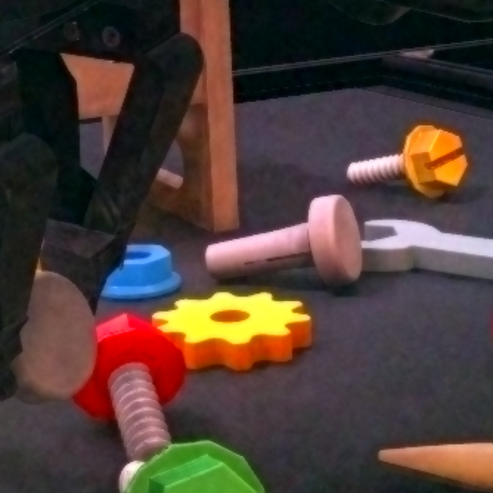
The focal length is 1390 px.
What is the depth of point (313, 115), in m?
0.866
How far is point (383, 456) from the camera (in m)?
0.345
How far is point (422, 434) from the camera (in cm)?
39.0
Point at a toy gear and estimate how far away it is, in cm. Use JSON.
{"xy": [245, 325], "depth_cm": 45.8}
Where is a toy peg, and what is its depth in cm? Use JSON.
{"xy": [328, 228], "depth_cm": 50.5}
